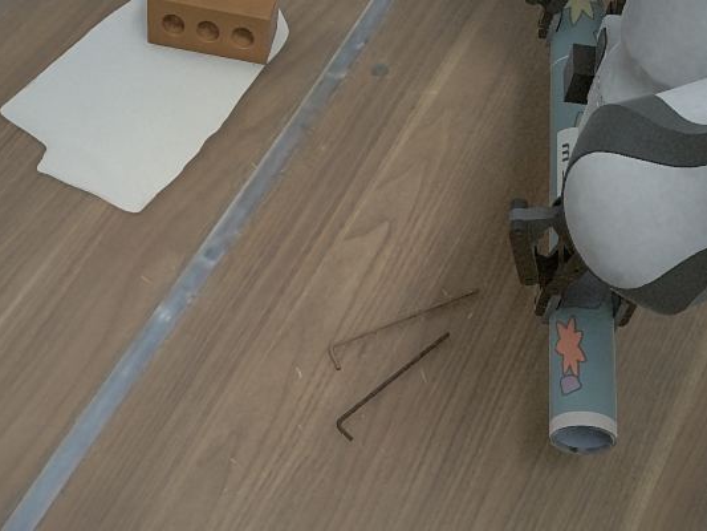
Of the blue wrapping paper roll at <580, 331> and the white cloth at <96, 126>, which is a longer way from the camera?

white cloth

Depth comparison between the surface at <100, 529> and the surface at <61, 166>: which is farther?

surface at <61, 166>

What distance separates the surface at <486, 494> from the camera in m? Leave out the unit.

0.924

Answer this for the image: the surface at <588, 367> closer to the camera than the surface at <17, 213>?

Yes

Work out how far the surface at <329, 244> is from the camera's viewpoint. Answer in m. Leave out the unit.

1.029

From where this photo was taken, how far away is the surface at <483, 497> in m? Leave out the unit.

0.922

